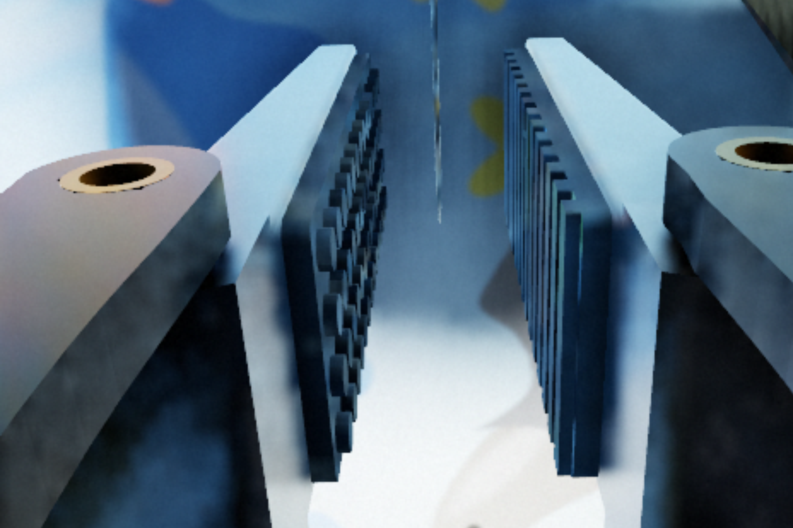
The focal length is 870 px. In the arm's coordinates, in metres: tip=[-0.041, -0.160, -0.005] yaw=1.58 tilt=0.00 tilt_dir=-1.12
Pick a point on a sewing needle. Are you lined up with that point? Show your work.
Sewing needle: pixel (434, 11)
Spot straight below the gripper: (443, 119)
Gap right in the picture: about -0.001 m
Gap up in the picture: about 0.015 m
Picture right, in the arm's axes = (cos(yaw), sin(yaw)) = (cos(1.58), sin(1.58)) = (-0.009, 1.000)
Picture up, in the arm's axes = (-sin(yaw), cos(yaw)) = (-1.000, -0.009)
Move = gap right * picture right + gap up * picture up = -0.001 * (-0.009, 1.000) + 0.015 * (-1.000, -0.009) = (-0.015, -0.001) m
New position = tip + move = (-0.041, -0.160) + (-0.015, -0.001) = (-0.056, -0.161) m
Length of the move = sqrt((-0.015)^2 + (-0.001)^2) = 0.015 m
Lined up (within 0.02 m)? 0.015 < 0.02, so yes
